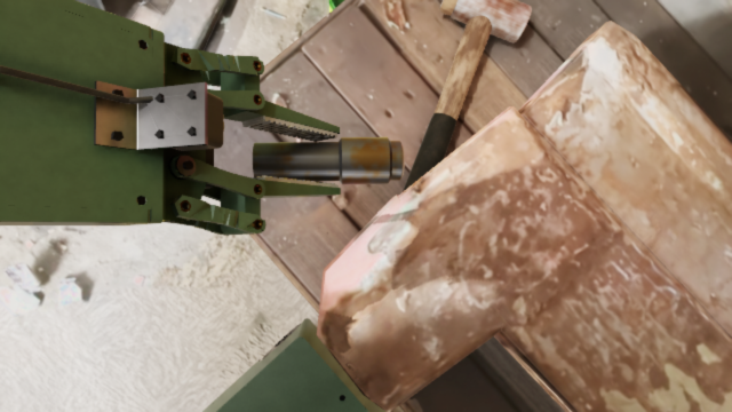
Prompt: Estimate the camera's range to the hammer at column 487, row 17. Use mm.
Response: 570

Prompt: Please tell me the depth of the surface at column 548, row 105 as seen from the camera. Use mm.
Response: 423

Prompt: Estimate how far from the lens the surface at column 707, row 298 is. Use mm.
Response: 413

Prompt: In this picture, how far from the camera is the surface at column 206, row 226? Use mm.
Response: 273

